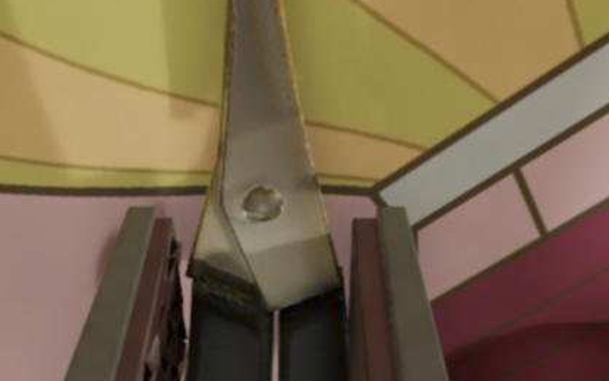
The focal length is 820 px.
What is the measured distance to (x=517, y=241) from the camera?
5.25 inches

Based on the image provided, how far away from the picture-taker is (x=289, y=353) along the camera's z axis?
10.4 cm

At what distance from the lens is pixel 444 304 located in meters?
0.14

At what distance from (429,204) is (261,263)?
39 millimetres

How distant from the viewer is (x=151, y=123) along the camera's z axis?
122mm

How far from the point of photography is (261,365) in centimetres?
10.5

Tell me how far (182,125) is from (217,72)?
1.0cm

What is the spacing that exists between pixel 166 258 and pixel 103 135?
3.6 centimetres

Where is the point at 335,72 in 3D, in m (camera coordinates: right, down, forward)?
(0.004, -0.017, 0.118)

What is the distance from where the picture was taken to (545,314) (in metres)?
0.14

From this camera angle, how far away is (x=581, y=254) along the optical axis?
0.14 metres

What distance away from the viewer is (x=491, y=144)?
0.12m

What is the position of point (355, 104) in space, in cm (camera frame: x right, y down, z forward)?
(0.7, -1.3, 12.1)

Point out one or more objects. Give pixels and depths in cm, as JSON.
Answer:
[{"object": "scissors", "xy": [259, 151], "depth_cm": 9.2}]
